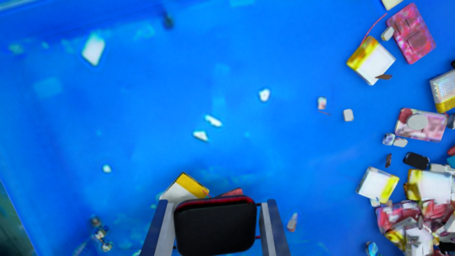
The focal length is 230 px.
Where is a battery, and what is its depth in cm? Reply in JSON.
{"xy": [383, 188], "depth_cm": 14.1}
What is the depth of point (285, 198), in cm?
14.5
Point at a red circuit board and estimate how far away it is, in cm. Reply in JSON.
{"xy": [416, 47], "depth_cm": 12.5}
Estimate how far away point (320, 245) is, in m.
0.152
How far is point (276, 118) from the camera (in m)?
0.135
